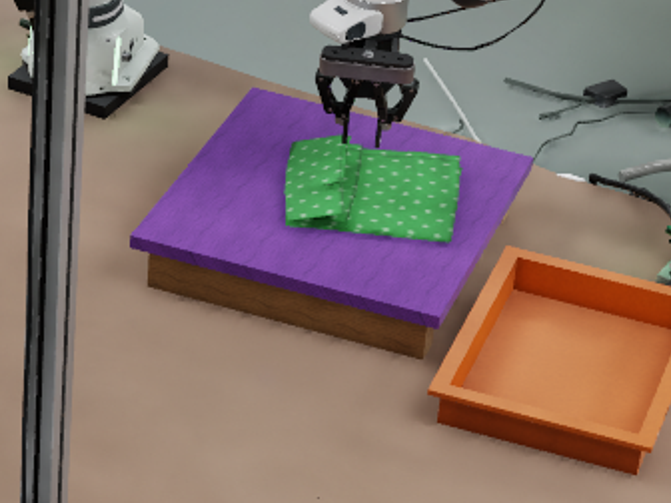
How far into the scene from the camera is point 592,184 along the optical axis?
3811 millimetres

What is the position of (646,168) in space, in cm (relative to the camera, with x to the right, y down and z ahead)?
(61.6, -16.5, 505.6)

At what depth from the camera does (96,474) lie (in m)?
3.13

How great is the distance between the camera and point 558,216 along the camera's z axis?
3.73 m

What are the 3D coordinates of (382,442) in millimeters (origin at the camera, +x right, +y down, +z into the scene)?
(59, 241, 3231)

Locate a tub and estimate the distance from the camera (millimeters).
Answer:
(590, 366), 3402 millimeters

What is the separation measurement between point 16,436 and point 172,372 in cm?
24.1

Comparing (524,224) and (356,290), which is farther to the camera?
(524,224)

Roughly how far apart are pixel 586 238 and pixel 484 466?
584 millimetres

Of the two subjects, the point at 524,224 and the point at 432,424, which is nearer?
the point at 432,424

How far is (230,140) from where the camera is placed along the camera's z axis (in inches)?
143.87

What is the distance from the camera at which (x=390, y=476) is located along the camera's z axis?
3173 millimetres

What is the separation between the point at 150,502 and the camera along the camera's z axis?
3093mm

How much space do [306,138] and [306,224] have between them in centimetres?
23.8

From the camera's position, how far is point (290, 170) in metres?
3.58

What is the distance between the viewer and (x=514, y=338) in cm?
344.3

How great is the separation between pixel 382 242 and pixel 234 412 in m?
0.35
